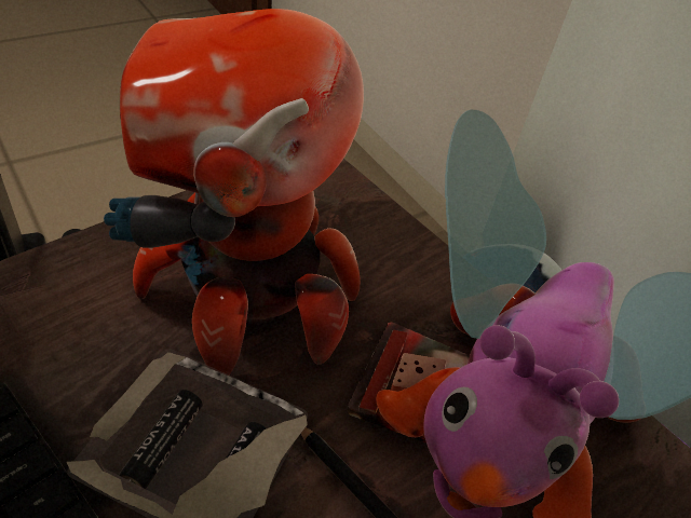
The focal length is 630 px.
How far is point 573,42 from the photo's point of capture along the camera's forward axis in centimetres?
103.6

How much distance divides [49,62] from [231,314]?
187.1 centimetres

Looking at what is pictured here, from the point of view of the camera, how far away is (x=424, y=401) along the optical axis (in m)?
0.299

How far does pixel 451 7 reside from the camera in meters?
1.304

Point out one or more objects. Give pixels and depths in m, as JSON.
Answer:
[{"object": "pink insect toy", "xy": [538, 381], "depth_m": 0.239}, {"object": "black battery", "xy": [163, 434], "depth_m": 0.292}, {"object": "orange robot toy", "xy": [254, 217], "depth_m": 0.293}, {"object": "black pencil", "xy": [369, 500], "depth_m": 0.292}]

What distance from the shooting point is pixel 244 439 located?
0.296 m

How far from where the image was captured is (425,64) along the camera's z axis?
1430mm

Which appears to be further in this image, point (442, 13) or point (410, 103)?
point (410, 103)

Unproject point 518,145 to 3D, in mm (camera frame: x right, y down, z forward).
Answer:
(349, -229, 1262)

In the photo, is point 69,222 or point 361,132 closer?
point 69,222

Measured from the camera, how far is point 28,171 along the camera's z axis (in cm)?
152.2

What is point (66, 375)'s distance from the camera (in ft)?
1.071

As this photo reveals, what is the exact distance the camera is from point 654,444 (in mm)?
341

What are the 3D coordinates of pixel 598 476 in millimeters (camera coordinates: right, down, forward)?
(131, 112, 323)

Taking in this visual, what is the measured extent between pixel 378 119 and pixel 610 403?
152.1 centimetres

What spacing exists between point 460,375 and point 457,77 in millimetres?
1204

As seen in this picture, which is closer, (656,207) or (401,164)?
(656,207)

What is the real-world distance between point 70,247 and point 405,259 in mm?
212
